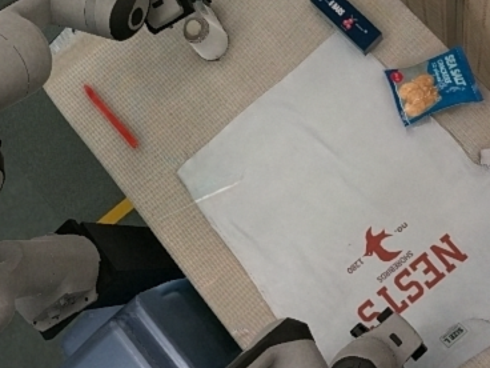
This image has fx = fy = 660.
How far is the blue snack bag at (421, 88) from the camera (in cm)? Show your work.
Real size ≈ 15.8 cm
Edge pixels: (393, 98), (472, 72)
Size in pixels = √((472 − 393)² + (98 − 72)²) = 83 px
Depth = focal length × real size ÷ size in pixels = 660 × 15.8 ÷ 83 = 125.6 cm
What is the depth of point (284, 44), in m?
1.400
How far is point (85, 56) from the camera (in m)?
1.513
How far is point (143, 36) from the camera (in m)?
1.484
